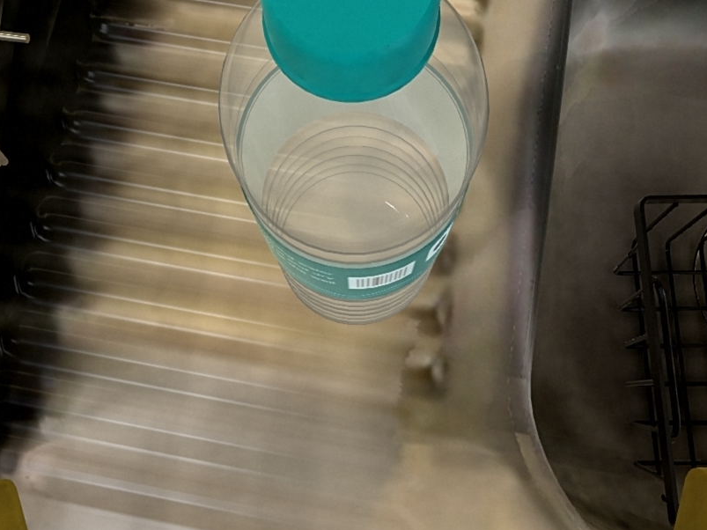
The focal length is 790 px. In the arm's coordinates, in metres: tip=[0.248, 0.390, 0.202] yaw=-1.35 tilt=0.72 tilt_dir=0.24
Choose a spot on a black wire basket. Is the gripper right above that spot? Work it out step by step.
Black wire basket: pixel (660, 387)
Where the gripper would land: (354, 439)
Gap right in the image ≈ 0.151 m
Gap up in the image ≈ 0.019 m
Image right, in the arm's axes = (cos(yaw), sin(yaw)) = (cos(-1.35), sin(-1.35)) = (0.219, -0.976)
Image up, in the arm's axes = (-sin(yaw), cos(yaw)) = (0.976, 0.219)
Move = gap right × image right + gap up × image up = 0.151 × (0.219, -0.976) + 0.019 × (0.976, 0.219) = (0.052, -0.143) m
Goal = tip + move = (0.248, 0.390) + (0.052, -0.143) = (0.300, 0.247) m
Length of the move = √(0.052² + (-0.143)²) = 0.152 m
Lined up (within 0.02 m)? 0.152 ≥ 0.02, so no
